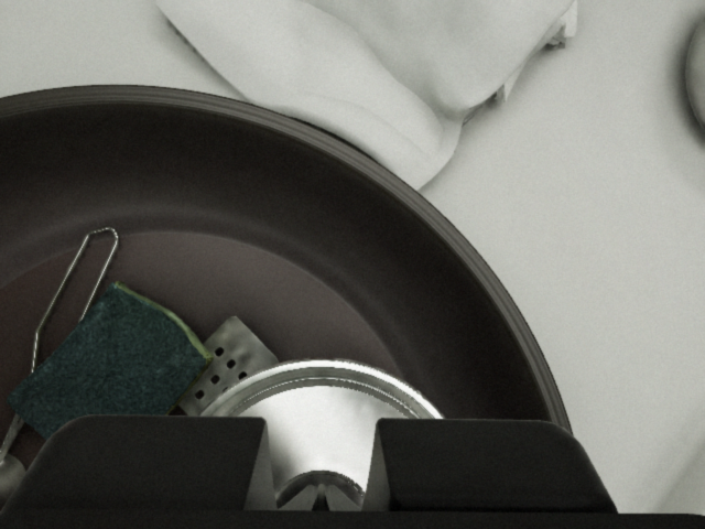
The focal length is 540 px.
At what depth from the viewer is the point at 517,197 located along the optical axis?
0.243 meters

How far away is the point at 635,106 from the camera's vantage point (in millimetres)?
248

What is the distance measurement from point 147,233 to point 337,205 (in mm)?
87

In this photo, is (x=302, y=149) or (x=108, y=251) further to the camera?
(x=108, y=251)

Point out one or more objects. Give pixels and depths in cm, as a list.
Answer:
- steel ladle (110, 254): 22.8 cm
- green sponge (112, 339): 20.6 cm

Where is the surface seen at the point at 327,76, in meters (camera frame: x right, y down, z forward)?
(-0.011, -0.082, 0.233)

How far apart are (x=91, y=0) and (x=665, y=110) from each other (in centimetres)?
26.8

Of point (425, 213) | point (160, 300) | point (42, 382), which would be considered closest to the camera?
point (425, 213)

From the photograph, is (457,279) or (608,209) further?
(608,209)

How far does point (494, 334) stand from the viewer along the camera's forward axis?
0.622ft

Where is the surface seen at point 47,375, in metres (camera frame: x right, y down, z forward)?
(-0.117, 0.042, 0.205)

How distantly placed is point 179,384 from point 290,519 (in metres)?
0.182

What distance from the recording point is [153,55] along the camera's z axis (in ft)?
0.796

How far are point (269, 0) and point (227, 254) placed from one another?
0.114m

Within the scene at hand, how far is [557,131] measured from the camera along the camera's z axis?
246 mm

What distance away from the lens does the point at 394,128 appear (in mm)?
225

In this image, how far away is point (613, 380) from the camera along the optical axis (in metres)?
0.238

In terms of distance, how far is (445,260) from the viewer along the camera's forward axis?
0.618ft
